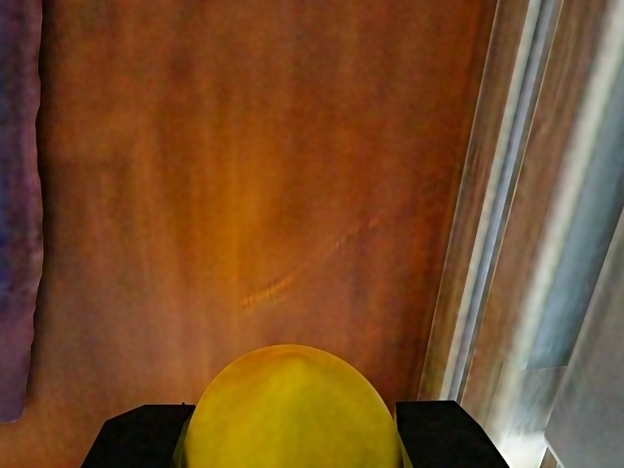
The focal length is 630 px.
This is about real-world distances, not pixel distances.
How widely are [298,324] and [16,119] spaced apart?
0.080 metres

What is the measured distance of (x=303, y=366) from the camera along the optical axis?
96 millimetres

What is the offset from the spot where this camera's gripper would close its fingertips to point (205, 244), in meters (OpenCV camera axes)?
(-0.020, -0.037, 0.016)

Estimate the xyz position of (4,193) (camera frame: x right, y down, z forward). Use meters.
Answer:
(-0.058, -0.008, 0.118)

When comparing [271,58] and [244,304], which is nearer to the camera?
[271,58]

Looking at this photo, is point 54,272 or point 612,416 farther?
point 54,272

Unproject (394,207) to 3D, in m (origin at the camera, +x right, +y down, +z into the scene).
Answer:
(0.019, -0.006, 0.147)

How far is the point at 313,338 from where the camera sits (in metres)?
0.162

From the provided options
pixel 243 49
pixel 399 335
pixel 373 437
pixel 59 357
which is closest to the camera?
pixel 373 437

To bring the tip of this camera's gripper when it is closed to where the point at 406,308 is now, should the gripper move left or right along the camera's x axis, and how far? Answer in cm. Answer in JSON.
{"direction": "right", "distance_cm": 2.8}

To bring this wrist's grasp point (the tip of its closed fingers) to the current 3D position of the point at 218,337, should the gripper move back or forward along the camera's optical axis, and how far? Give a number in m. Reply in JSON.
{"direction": "forward", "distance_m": 0.030}

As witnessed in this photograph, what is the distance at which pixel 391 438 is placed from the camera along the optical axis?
10.5 centimetres

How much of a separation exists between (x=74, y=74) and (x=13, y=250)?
37mm

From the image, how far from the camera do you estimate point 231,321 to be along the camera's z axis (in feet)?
0.503

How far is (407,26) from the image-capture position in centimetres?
12.5

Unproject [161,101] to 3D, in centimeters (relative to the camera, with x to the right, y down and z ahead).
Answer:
(-2.9, -2.6, 12.2)

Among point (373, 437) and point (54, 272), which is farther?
point (54, 272)

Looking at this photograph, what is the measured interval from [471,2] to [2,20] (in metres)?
0.086

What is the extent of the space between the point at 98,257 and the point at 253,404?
0.193 feet

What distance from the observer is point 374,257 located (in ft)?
0.501

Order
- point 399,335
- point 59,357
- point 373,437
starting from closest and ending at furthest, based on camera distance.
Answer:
1. point 373,437
2. point 59,357
3. point 399,335

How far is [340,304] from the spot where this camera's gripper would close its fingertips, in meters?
0.041

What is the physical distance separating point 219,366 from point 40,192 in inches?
2.49

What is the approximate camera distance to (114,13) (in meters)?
0.112

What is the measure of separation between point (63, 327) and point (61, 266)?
1.7 centimetres

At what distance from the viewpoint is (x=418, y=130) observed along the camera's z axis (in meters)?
0.138

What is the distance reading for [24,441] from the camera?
0.519 ft
